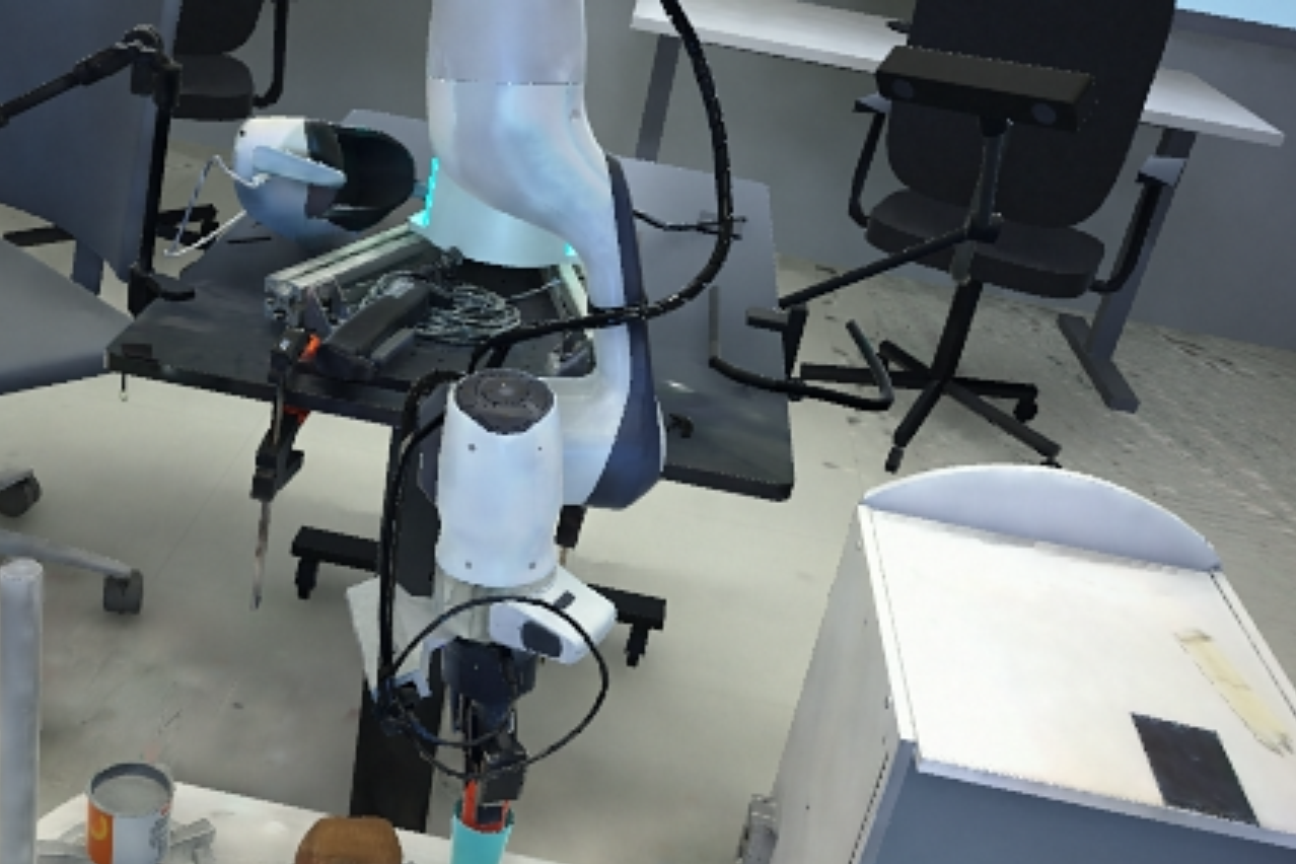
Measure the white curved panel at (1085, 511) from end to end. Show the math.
Physical size ≈ 20.3 cm
Opposite edges: (904, 477), (1198, 533)
Size in the image = √((1198 − 904)² + (533 − 477)²) = 299 px
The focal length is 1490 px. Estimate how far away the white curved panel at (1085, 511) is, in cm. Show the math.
Distance from the camera = focal length × physical size / size in the image = 1490 × 20.3 / 299 = 101.2 cm
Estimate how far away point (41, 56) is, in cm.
210.1
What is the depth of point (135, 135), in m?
1.933
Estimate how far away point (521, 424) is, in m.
0.990
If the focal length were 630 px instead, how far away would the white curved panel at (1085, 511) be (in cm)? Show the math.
Distance from the camera = focal length × physical size / size in the image = 630 × 20.3 / 299 = 42.8 cm
